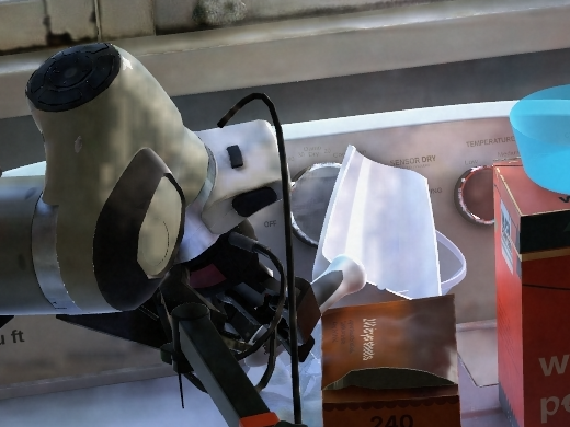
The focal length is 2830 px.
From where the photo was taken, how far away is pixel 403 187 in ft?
7.894

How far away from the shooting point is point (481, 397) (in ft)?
7.614

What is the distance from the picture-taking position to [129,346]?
2394 millimetres

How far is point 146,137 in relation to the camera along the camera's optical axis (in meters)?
1.921

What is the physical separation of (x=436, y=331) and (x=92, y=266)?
0.368 meters

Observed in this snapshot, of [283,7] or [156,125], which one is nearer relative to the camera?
[156,125]

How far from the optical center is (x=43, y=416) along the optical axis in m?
2.346

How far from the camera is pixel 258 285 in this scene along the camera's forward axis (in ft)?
6.784

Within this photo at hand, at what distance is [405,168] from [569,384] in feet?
1.039

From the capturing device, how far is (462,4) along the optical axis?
2688 millimetres

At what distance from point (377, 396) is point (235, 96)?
0.668 metres

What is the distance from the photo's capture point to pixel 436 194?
2.442 metres

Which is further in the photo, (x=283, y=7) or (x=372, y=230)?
(x=283, y=7)

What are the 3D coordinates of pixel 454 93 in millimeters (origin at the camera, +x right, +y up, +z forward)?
(162, 115, 2716)

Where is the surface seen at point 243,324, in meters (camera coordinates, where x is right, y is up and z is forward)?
(-0.031, -0.085, 2.170)

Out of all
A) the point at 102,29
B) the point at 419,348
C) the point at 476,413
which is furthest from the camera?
the point at 102,29

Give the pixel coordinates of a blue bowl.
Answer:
(565,157)
